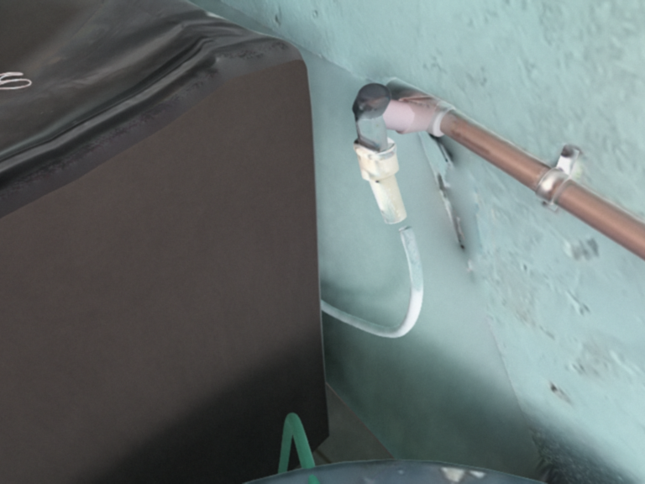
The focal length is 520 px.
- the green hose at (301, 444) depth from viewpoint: 0.578 meters
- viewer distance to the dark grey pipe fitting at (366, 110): 0.448 meters
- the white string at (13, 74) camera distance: 0.486 meters
